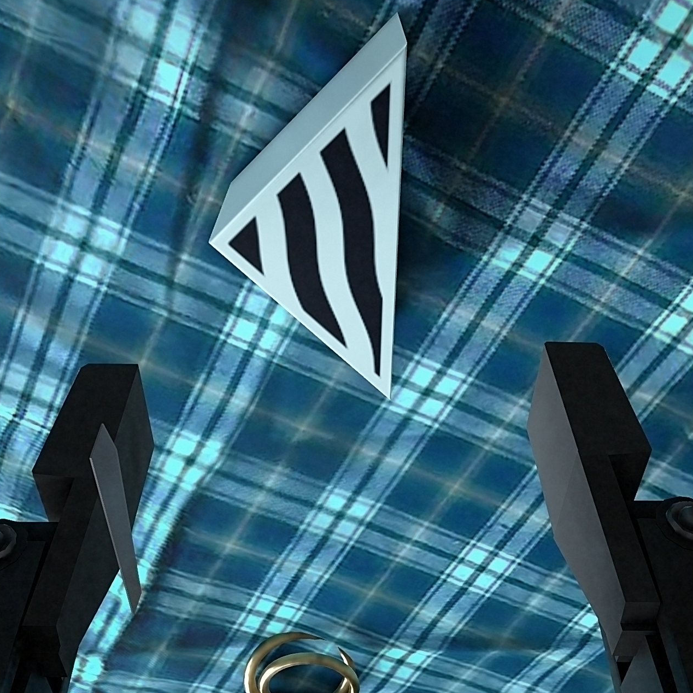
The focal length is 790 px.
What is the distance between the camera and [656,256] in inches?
5.89

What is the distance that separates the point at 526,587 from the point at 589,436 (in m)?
0.12

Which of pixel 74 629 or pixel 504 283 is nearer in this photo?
pixel 74 629

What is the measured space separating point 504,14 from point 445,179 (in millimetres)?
29

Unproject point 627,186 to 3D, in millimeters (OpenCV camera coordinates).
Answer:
(51, -29, 142)

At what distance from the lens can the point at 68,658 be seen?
0.07 meters

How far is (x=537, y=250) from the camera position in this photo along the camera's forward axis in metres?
0.15

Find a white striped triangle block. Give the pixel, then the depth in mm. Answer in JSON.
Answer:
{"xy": [335, 197], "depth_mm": 115}

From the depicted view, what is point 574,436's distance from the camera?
8.6cm

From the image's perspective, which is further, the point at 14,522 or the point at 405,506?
the point at 405,506

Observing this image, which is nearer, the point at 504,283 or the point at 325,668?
the point at 504,283

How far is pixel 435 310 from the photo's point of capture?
0.512 feet

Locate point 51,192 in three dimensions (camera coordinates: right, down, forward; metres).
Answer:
(-0.054, -0.028, 0.144)

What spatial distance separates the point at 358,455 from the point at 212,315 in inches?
1.80

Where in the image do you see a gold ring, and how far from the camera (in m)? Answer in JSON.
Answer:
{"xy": [262, 651], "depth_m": 0.204}

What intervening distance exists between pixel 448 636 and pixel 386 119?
0.14 metres

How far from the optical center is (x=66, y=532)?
8.0 centimetres

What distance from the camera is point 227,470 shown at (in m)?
0.18

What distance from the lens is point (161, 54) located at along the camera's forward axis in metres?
0.13
